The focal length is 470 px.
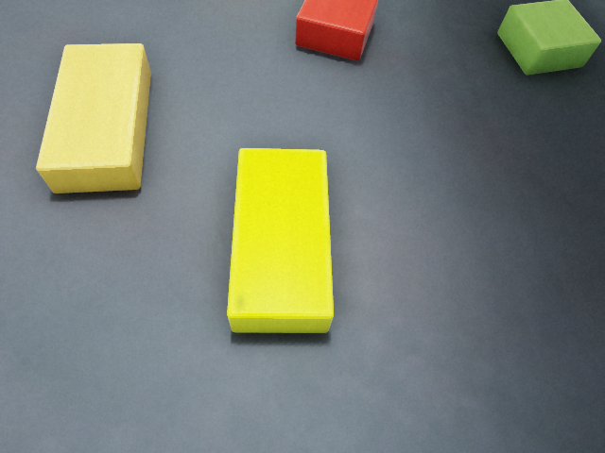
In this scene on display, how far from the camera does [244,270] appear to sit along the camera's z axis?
0.451 ft

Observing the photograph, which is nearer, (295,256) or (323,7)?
(295,256)

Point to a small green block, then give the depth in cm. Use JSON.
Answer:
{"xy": [570, 47], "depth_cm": 20.0}

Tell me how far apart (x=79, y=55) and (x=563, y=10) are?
0.208 meters

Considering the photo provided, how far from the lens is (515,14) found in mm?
208

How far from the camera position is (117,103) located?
16.8 centimetres

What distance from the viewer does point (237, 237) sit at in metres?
0.143

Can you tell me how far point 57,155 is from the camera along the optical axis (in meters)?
0.155

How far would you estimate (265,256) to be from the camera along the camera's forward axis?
0.459 feet

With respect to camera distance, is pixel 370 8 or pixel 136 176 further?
pixel 370 8

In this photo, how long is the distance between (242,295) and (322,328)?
0.087 feet

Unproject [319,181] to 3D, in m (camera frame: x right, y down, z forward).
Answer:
(0.005, -0.015, 0.155)

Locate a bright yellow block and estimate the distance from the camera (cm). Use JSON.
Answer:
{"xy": [281, 274], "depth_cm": 13.7}

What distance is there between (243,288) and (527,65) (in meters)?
0.163

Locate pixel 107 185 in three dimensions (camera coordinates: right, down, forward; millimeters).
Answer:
(-68, -14, 163)

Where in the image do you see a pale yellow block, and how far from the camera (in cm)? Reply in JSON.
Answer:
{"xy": [98, 77], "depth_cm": 17.4}

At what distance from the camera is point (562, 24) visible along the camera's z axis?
20.5 cm

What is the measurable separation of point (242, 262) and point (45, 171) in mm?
74

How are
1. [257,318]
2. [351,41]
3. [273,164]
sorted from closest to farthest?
[257,318] < [273,164] < [351,41]

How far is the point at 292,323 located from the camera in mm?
135
